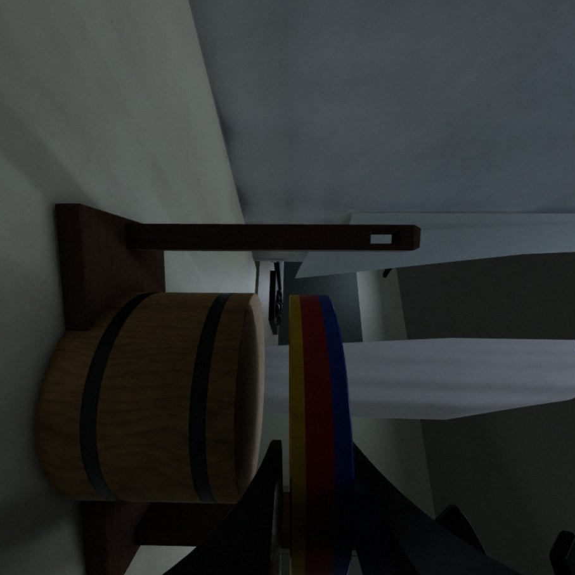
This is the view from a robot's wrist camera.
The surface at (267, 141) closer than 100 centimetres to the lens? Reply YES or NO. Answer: YES
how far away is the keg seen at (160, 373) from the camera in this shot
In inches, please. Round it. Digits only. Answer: 5
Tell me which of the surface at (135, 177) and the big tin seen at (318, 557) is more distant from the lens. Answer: surface at (135, 177)
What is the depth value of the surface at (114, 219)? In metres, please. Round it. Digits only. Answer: 0.17
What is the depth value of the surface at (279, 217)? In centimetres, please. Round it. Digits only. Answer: 68
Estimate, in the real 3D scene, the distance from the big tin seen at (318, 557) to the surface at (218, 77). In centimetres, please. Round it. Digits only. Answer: 51
